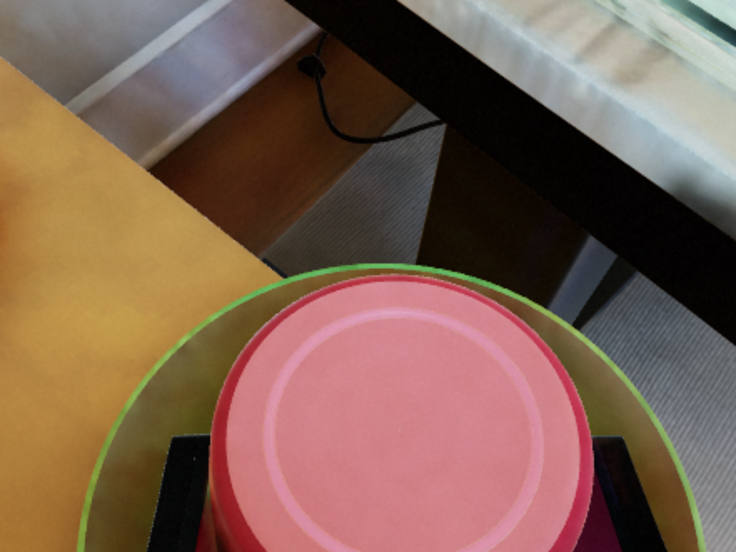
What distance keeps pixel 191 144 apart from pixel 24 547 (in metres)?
1.086

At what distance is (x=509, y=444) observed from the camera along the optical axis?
10.9 centimetres

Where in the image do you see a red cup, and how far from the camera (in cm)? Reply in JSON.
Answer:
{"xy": [418, 404], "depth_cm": 11.2}

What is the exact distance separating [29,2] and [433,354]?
0.918 m

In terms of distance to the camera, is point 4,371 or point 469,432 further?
point 4,371

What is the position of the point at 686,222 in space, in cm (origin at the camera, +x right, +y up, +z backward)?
(13.7, 2.2, -35.0)

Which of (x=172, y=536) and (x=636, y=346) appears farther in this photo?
(x=636, y=346)

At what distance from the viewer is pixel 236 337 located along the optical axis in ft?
0.583

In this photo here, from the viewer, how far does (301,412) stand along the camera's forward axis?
0.363 ft

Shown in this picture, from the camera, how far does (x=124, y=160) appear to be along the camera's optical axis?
249 mm

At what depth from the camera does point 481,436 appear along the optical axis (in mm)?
110

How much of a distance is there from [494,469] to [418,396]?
0.58 inches

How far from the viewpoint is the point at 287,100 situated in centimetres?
127.6

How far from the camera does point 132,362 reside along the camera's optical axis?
0.214m

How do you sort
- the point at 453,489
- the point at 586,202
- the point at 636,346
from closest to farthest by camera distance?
the point at 453,489, the point at 586,202, the point at 636,346

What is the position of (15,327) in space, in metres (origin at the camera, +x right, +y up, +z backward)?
(-0.100, -0.015, -0.217)

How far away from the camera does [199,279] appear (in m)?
0.229

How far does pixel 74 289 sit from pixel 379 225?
0.942 m
